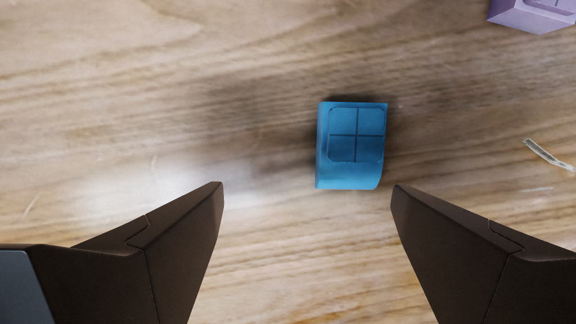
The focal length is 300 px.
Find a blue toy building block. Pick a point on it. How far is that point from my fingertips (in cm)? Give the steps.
Where the fingertips would meet: at (307, 196), depth ≈ 11.1 cm
Blue toy building block: at (355, 169), depth ≈ 14.9 cm
Forward = object depth − fingertip depth = 14.9 − 11.1 = 3.8 cm
Right of the fingertips ≈ 2.6 cm
Down from the fingertips ≈ -0.9 cm
Total distance = √(forward² + right² + down²) = √(3.8² + 2.6² + (-0.9)²) = 4.7 cm
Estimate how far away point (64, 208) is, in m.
0.166
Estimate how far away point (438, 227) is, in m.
0.080
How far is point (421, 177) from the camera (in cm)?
17.0
